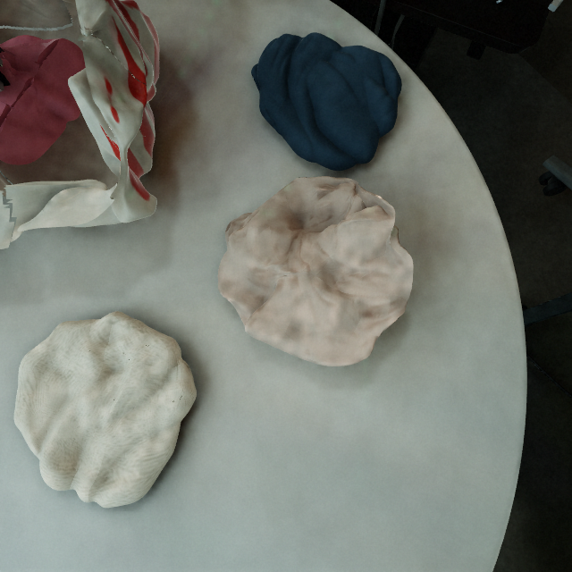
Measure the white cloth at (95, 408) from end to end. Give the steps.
True span ≈ 15.9 cm
Opposite edges: (62, 490), (133, 318)
Apparent span = √((133 - 62)² + (490 - 318)²) = 186 px
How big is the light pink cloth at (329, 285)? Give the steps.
True span ≈ 17.4 cm
Opposite edges: (271, 197), (372, 349)
Apparent span = √((372 - 271)² + (349 - 197)²) = 182 px
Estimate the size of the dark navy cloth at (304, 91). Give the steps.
True span ≈ 16.9 cm
Opposite edges: (251, 71), (394, 125)
Apparent span = √((394 - 251)² + (125 - 71)²) = 153 px
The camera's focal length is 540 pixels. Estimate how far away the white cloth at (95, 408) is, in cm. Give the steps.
Distance = focal length · true span / apparent span = 540 · 15.9 / 186 = 46.2 cm
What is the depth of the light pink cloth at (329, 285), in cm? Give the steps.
Distance = focal length · true span / apparent span = 540 · 17.4 / 182 = 51.6 cm
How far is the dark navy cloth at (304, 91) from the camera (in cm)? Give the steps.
Distance = focal length · true span / apparent span = 540 · 16.9 / 153 = 59.6 cm
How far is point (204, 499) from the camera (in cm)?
48.2
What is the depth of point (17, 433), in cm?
50.0
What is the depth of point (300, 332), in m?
0.481
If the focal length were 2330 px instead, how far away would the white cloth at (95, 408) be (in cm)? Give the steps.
Distance = focal length · true span / apparent span = 2330 · 15.9 / 186 = 199.2 cm
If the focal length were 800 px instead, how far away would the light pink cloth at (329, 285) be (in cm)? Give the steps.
Distance = focal length · true span / apparent span = 800 · 17.4 / 182 = 76.5 cm
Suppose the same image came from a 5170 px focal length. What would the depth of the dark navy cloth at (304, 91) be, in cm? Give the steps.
Distance = focal length · true span / apparent span = 5170 · 16.9 / 153 = 571.1 cm
